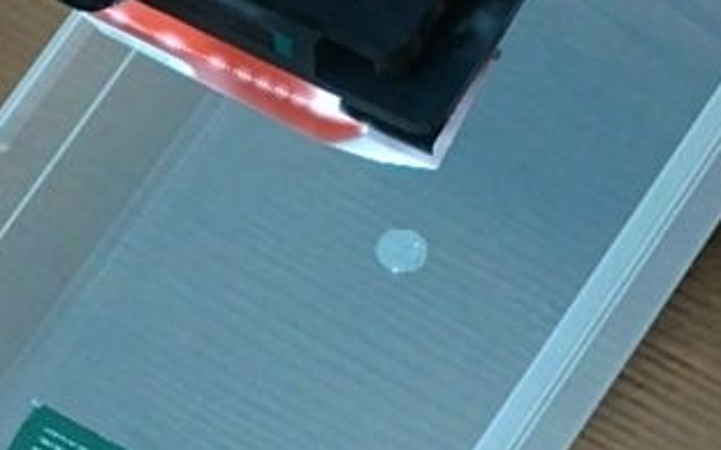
Straight-line distance, the surface at 432,47 to the surface at 286,38: 0.1 ft.
Measured from the camera, the surface at 511,10 is 4.1 ft away.
The camera depth at the surface at 432,47 is 4.1 ft.
The distance between the lens and the surface at 198,17 is 4.1 ft.
Along the camera's viewing axis, the surface at 286,38 is 4.0 ft out.
